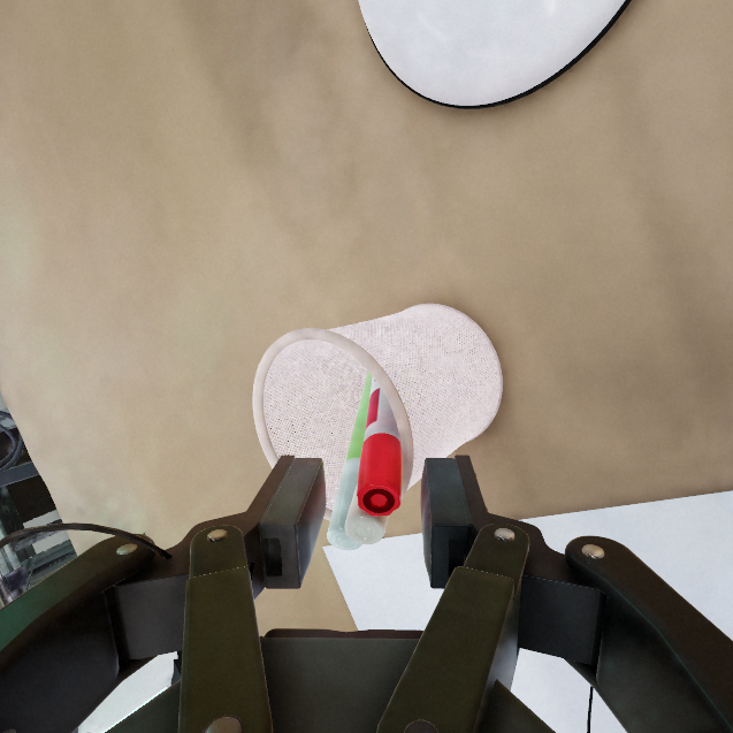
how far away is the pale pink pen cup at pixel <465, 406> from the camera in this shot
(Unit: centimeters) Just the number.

22.9

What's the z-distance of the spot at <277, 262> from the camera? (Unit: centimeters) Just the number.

34.1

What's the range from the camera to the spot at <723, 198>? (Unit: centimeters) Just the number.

18.7

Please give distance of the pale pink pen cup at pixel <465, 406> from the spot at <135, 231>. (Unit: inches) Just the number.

13.5

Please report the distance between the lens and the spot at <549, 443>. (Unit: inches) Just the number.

9.9

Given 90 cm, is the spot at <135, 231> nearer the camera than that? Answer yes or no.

yes

